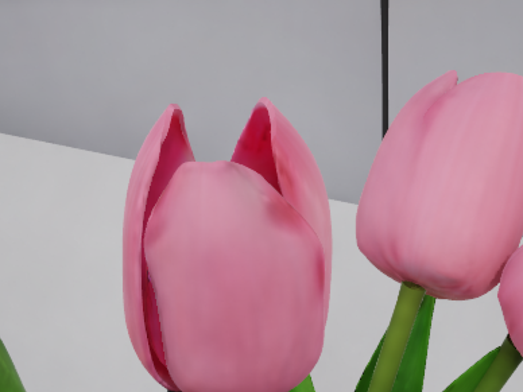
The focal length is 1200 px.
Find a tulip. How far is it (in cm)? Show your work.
Pixel: (231, 307)
Opposite edges: (122, 290), (330, 290)
Span in pixels = 330 - 122 = 208 px
Physical span ~ 2.9 cm
Depth = focal length * physical span / span in pixels = 1200 * 2.9 / 208 = 16.7 cm
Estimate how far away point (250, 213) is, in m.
0.15
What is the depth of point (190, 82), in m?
0.63
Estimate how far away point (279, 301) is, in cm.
15.9
